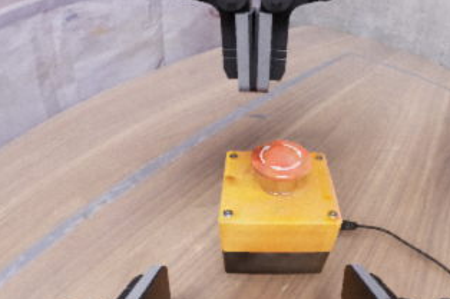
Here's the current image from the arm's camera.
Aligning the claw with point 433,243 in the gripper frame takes 170 millimeters to the right and 22 millimeters down.
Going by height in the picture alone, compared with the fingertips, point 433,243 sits higher.
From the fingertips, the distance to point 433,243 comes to 192 millimeters.
